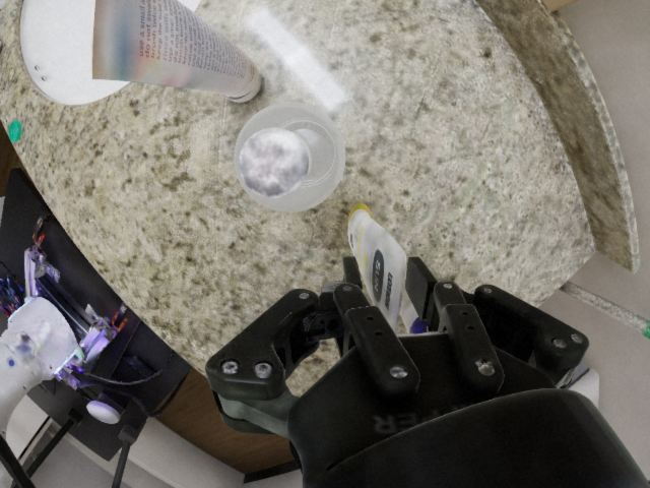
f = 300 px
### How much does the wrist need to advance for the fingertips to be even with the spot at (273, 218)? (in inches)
4.8 inches

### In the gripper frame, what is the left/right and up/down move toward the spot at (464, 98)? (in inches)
right by 4.0 inches; up by 4.9 inches

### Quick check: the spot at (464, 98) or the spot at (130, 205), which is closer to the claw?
the spot at (464, 98)

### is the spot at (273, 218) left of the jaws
yes

